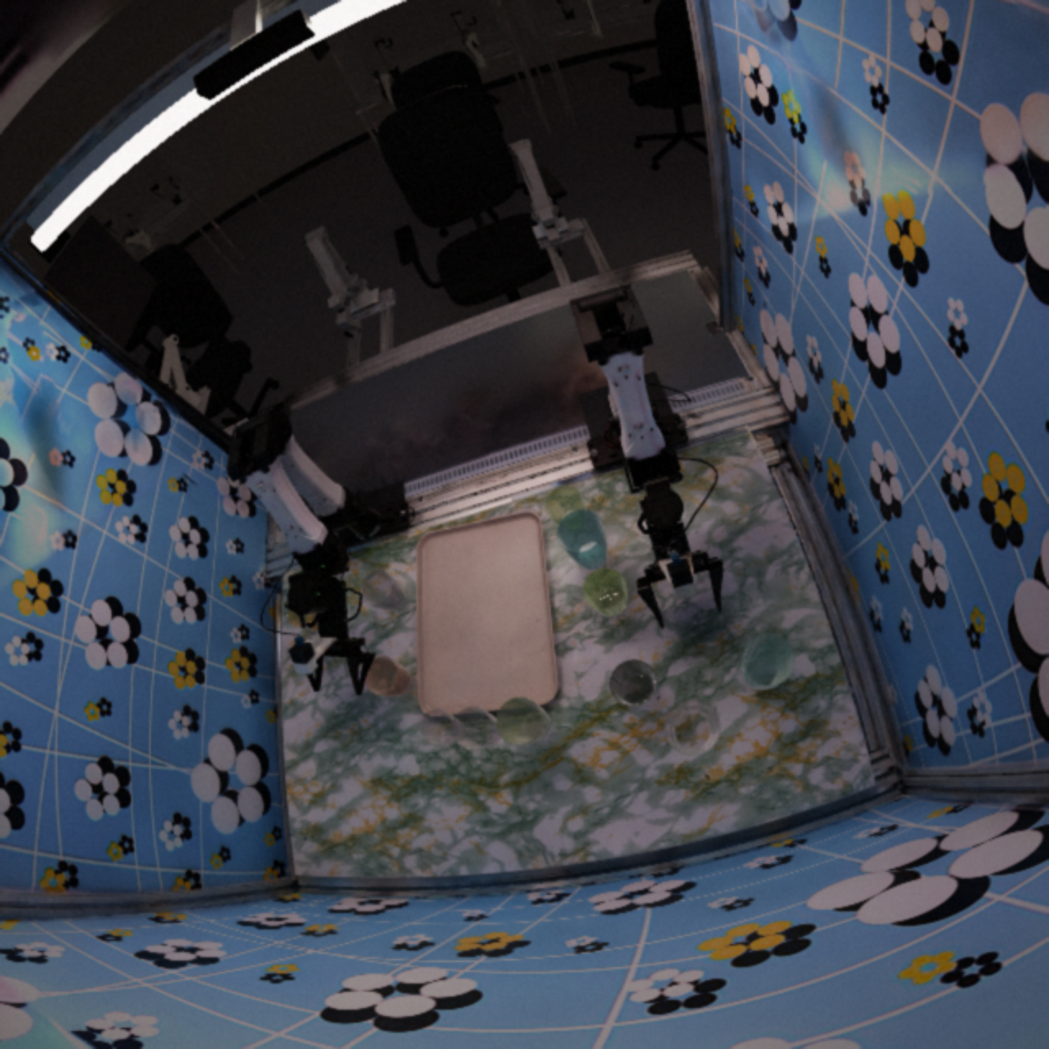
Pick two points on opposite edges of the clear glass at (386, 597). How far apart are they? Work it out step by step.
Real size ≈ 9.1 cm
Edge pixels: (366, 577), (398, 609)
Size in pixels = √((398 - 366)² + (609 - 577)²) = 45 px
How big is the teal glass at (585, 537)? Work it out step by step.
Real size ≈ 10.5 cm
Edge pixels: (564, 516), (606, 557)
Size in pixels = √((606 - 564)² + (557 - 516)²) = 59 px
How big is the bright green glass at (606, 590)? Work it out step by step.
Real size ≈ 8.2 cm
Edge pixels: (590, 574), (624, 608)
Size in pixels = √((624 - 590)² + (608 - 574)²) = 48 px
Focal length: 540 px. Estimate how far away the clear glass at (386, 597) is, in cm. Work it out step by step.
Distance = focal length × real size / size in pixels = 540 × 9.1 / 45 = 109.2 cm
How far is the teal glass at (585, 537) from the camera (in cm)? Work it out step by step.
Distance = focal length × real size / size in pixels = 540 × 10.5 / 59 = 96.1 cm
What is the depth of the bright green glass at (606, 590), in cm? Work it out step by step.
Distance = focal length × real size / size in pixels = 540 × 8.2 / 48 = 92.2 cm
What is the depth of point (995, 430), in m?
0.369
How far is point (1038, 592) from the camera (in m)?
0.346
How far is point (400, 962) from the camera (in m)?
0.464
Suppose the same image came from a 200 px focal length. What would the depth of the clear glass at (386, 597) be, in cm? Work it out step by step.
Distance = focal length × real size / size in pixels = 200 × 9.1 / 45 = 40.4 cm
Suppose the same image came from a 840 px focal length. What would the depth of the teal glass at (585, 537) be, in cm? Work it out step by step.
Distance = focal length × real size / size in pixels = 840 × 10.5 / 59 = 149.5 cm
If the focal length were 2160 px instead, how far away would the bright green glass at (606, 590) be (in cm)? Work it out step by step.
Distance = focal length × real size / size in pixels = 2160 × 8.2 / 48 = 369.0 cm
